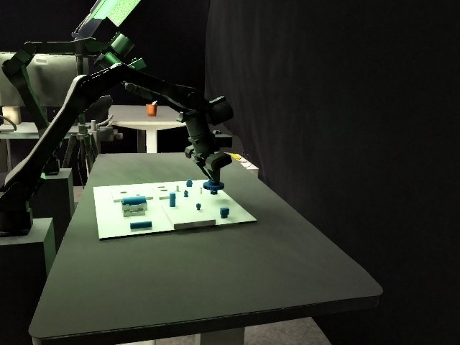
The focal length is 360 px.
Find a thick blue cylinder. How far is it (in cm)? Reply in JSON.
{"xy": [131, 201], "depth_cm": 95.3}
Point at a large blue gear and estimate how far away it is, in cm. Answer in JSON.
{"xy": [212, 185], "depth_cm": 104.2}
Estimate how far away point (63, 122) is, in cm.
80.7
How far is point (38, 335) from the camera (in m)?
0.514
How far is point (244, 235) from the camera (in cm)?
86.6
